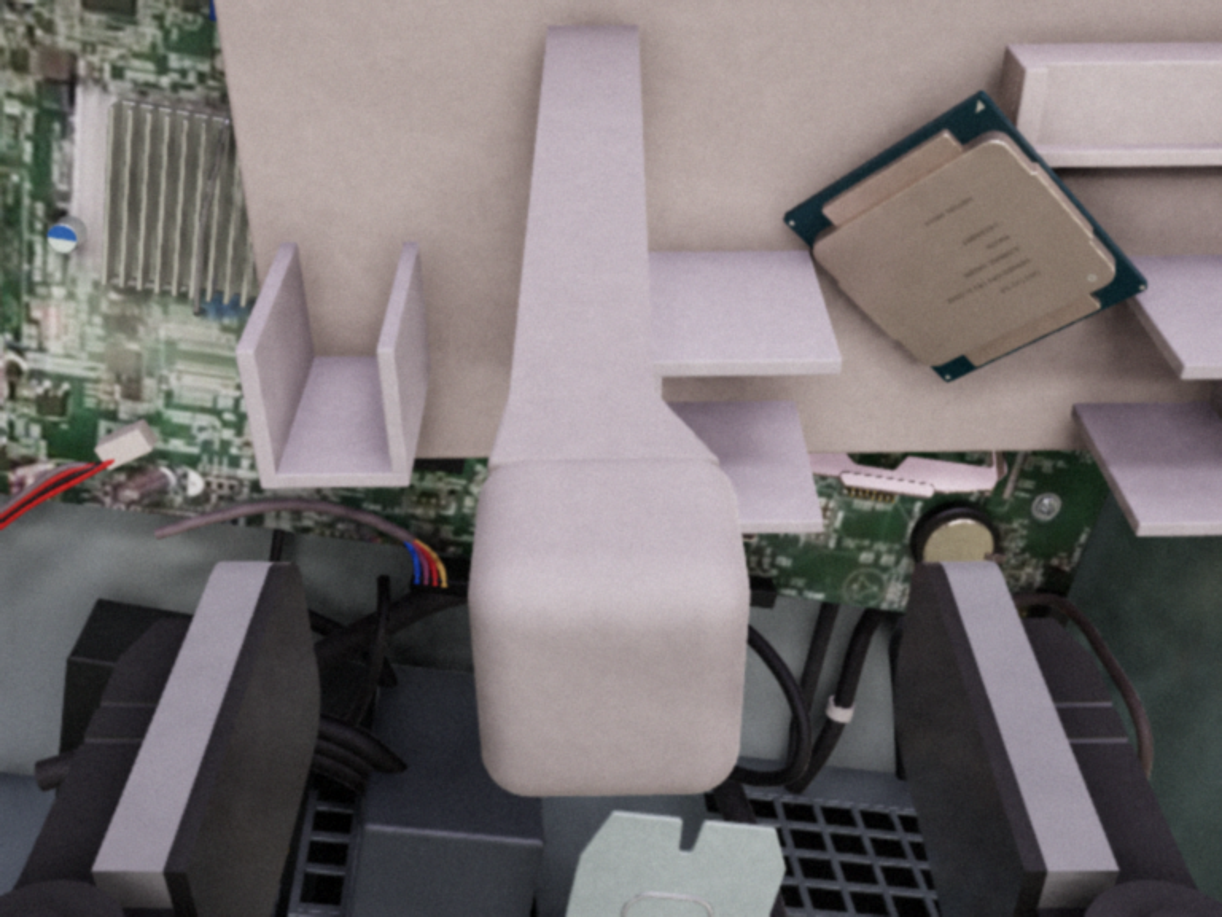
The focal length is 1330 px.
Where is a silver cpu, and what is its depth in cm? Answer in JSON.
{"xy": [972, 190], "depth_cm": 23.7}
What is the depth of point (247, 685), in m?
0.108
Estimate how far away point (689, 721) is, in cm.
12.5
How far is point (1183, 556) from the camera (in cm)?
34.1
